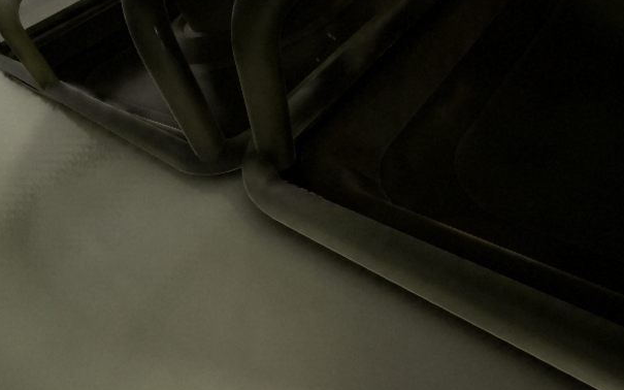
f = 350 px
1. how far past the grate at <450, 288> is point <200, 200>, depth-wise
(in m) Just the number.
0.033
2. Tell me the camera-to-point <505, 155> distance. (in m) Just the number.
0.084
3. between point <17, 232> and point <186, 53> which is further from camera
point <186, 53>
